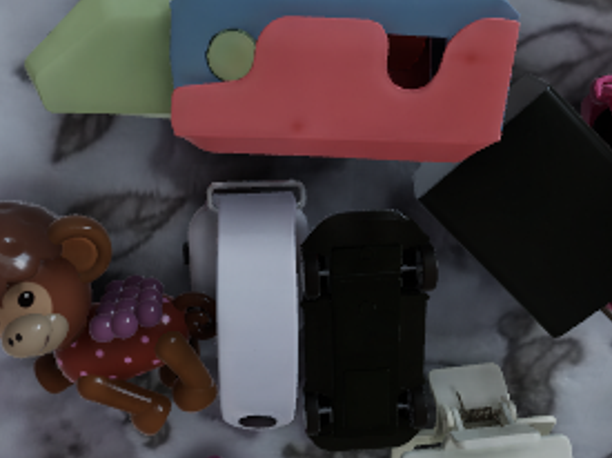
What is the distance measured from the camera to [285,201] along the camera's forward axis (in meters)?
0.174

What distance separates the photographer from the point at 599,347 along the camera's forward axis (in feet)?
0.742

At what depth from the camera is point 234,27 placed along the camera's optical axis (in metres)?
0.136

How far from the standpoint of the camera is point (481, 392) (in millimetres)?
215

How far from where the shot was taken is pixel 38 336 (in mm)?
162

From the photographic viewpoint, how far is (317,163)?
193mm

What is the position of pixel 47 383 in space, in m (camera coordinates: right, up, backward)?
(-0.079, -0.047, -0.196)

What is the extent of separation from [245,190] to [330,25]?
0.070 m

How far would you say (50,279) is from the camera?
167mm

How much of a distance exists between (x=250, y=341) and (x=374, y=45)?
0.073m

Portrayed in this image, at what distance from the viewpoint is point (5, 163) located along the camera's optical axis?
0.181m

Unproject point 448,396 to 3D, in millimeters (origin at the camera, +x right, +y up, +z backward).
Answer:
(43, -52, -214)
